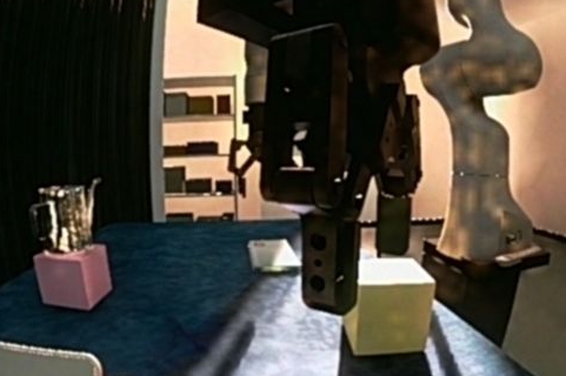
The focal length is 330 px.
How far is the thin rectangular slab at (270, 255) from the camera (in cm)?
57.6
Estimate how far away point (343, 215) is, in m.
0.109
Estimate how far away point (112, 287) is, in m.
0.418
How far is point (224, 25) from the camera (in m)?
0.159
